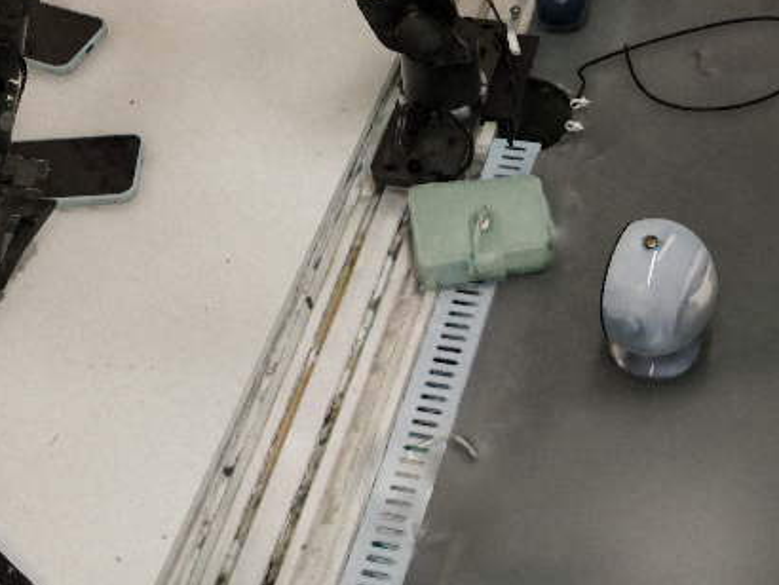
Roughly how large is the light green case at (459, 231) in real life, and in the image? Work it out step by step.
Actual span ≈ 10.1 cm
Opposite edges: (412, 237), (548, 220)
Apparent span = √((548 - 412)² + (237 - 220)²) = 137 px
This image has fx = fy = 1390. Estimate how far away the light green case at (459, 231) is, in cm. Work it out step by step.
Depth = focal length × actual span / apparent span = 1390 × 10.1 / 137 = 102.5 cm
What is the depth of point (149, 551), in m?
0.918
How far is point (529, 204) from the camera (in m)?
1.030
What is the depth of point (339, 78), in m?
1.190
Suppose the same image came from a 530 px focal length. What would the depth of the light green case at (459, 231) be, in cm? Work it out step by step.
Depth = focal length × actual span / apparent span = 530 × 10.1 / 137 = 39.1 cm
